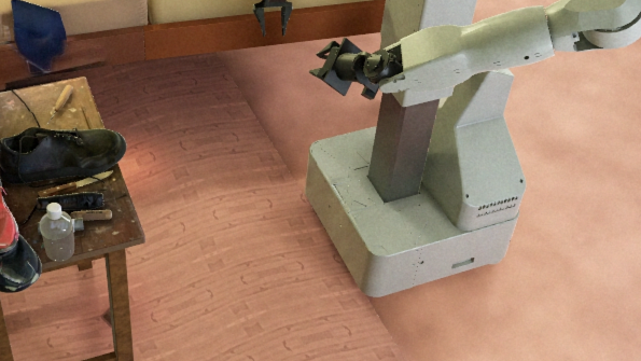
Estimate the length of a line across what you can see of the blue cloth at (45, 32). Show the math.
Actual size ≈ 15.1 cm
Edges: (14, 37), (64, 29)
Size in pixels = √((64 - 14)² + (37 - 29)²) = 51 px
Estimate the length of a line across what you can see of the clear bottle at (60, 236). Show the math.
Actual size ≈ 6.5 cm
Edges: (43, 239), (74, 234)
Size in pixels = √((74 - 43)² + (239 - 234)²) = 31 px
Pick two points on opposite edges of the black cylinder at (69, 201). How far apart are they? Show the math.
Actual size ≈ 14.7 cm
Edges: (36, 202), (103, 200)
Size in pixels = √((103 - 36)² + (202 - 200)²) = 67 px
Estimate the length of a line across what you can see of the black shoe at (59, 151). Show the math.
Actual size ≈ 11.5 cm
Edges: (57, 130), (63, 177)
Size in pixels = √((63 - 57)² + (177 - 130)²) = 47 px
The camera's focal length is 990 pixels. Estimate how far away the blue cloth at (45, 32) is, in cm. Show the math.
Depth = focal length · actual size / size in pixels = 990 · 15.1 / 51 = 293.1 cm
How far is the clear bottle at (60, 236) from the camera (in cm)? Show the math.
Depth = focal length · actual size / size in pixels = 990 · 6.5 / 31 = 207.6 cm
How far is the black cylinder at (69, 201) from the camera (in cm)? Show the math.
Depth = focal length · actual size / size in pixels = 990 · 14.7 / 67 = 217.2 cm
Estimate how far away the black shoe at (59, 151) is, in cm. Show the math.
Depth = focal length · actual size / size in pixels = 990 · 11.5 / 47 = 242.2 cm
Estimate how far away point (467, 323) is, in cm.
293.3
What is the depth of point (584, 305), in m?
3.003
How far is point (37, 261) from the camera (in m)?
2.102
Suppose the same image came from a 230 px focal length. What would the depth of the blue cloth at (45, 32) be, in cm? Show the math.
Depth = focal length · actual size / size in pixels = 230 · 15.1 / 51 = 68.1 cm
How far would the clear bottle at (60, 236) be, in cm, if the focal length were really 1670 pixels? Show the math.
Depth = focal length · actual size / size in pixels = 1670 · 6.5 / 31 = 350.2 cm
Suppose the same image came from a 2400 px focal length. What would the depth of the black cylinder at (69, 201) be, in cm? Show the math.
Depth = focal length · actual size / size in pixels = 2400 · 14.7 / 67 = 526.6 cm
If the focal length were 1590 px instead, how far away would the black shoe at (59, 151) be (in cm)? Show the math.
Depth = focal length · actual size / size in pixels = 1590 · 11.5 / 47 = 389.0 cm
